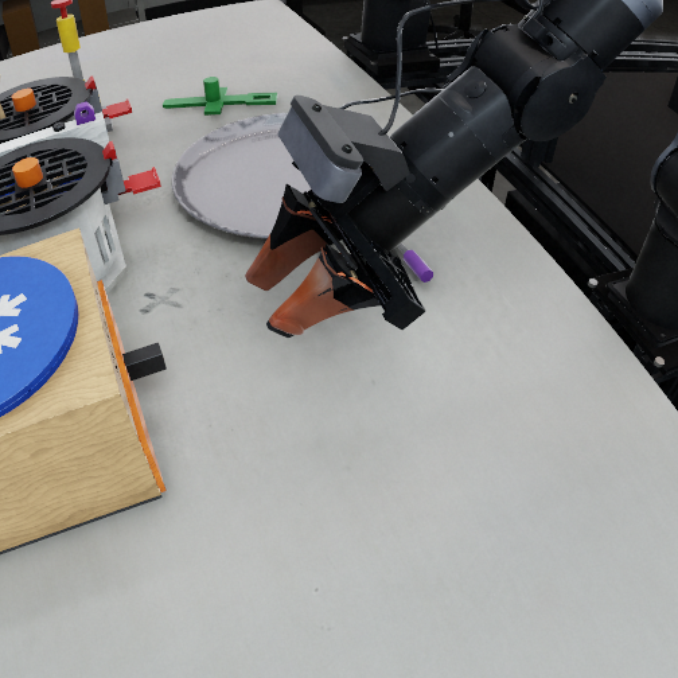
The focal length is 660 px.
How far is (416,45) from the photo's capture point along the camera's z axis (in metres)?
0.93

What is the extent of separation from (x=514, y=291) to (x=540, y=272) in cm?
4.4

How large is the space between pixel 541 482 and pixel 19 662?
0.39 meters

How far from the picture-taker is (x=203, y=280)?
60.8cm

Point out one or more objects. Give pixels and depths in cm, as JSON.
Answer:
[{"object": "grille", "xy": [26, 215], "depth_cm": 50.6}]

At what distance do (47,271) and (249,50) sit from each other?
2.330ft

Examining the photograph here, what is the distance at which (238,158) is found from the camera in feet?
2.47

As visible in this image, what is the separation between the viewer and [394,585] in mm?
409

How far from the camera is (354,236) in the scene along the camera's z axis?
1.299ft

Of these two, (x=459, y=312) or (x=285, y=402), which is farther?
(x=459, y=312)

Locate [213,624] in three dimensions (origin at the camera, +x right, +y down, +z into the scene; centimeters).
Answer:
(-8.1, 18.1, 38.7)

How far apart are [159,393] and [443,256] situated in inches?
11.83

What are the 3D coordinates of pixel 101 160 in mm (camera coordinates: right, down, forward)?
(-211, -167, 559)

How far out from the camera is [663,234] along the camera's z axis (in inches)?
19.86

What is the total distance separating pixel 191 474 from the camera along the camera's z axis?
46.5 cm

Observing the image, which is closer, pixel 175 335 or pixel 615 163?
pixel 175 335

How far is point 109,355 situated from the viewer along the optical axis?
38.1 cm

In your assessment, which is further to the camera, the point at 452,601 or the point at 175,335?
the point at 175,335
